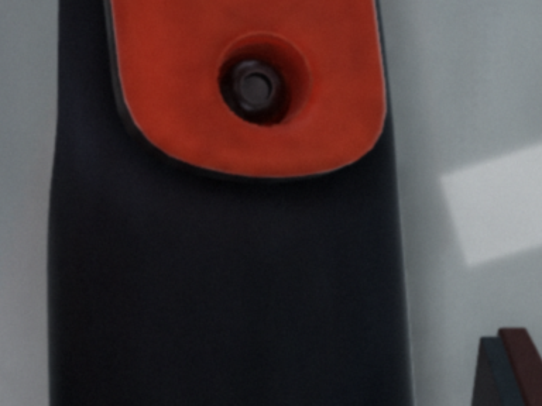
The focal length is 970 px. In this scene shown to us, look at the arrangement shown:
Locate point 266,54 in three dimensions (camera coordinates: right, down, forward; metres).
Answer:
(-0.001, -0.023, 0.154)

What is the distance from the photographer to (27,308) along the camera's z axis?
8.75 inches

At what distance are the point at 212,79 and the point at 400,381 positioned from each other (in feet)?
0.189

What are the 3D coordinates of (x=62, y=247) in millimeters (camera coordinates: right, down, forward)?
(-32, 7, 151)

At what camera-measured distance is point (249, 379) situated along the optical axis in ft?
0.479

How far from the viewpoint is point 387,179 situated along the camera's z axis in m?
0.162

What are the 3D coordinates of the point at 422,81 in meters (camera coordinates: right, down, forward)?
(0.032, -0.026, 0.208)

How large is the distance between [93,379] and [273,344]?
0.028 metres

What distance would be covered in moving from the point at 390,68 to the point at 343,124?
69 millimetres

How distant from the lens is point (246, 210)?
0.150 meters

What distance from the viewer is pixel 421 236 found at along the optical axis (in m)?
0.201

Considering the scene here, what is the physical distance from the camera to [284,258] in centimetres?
15.1

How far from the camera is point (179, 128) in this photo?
0.138m

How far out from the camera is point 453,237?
0.199 metres

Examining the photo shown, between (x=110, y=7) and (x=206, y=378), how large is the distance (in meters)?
0.058

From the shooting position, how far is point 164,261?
0.147 metres
